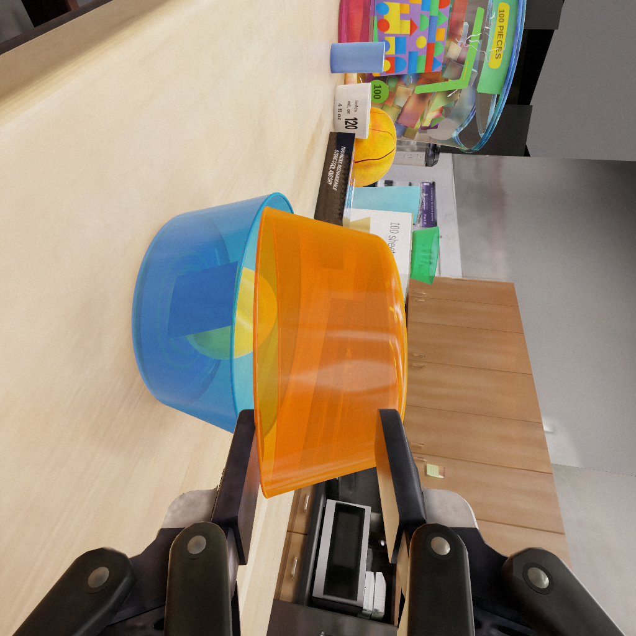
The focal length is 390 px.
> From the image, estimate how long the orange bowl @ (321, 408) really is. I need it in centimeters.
9 centimetres
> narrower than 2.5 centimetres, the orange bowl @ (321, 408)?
Nope
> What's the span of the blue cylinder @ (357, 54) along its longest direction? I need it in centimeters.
8 centimetres
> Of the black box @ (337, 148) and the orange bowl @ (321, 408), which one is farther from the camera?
The black box
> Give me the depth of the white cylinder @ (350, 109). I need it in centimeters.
63 centimetres
